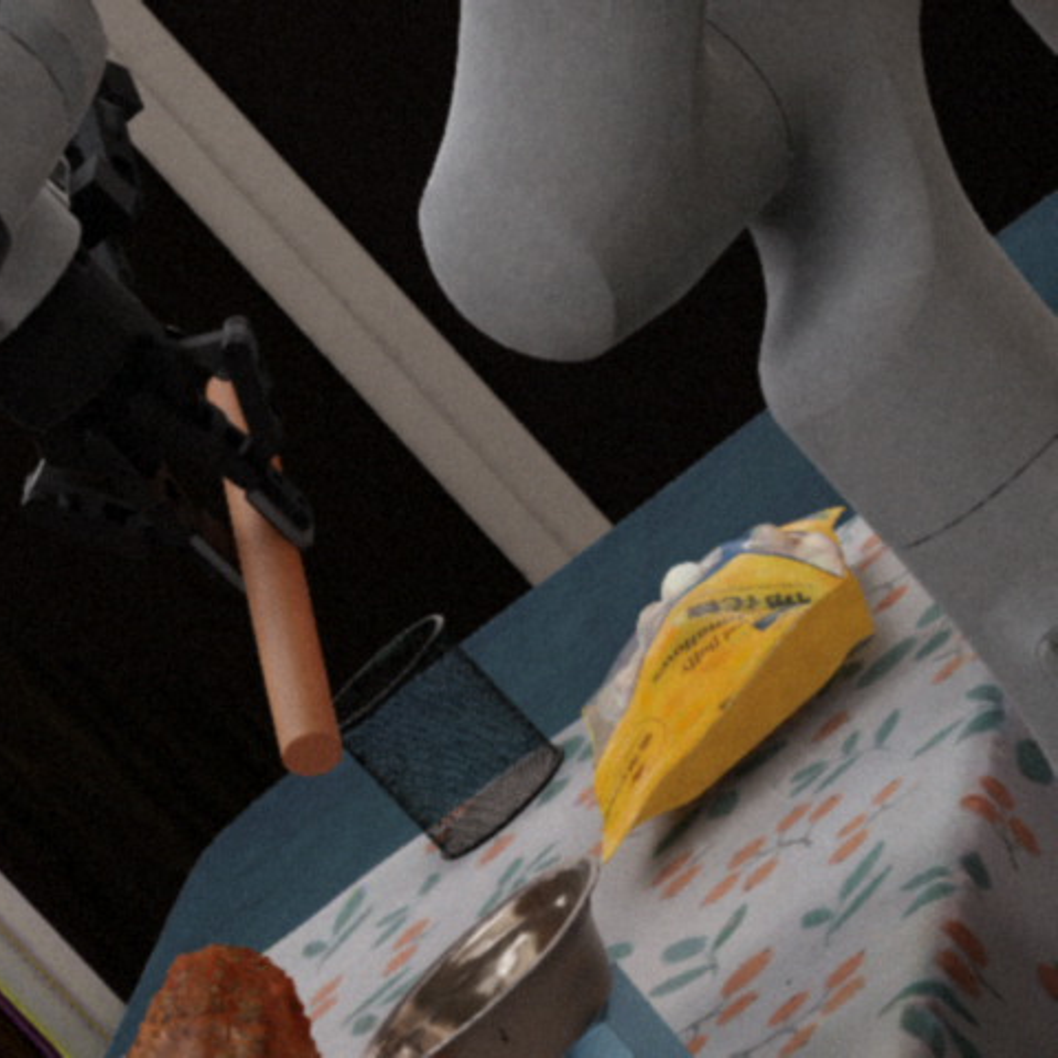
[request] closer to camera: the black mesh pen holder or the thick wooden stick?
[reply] the thick wooden stick
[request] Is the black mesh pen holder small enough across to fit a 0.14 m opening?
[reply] yes
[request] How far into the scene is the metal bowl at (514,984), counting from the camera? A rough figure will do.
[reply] 2.5 m
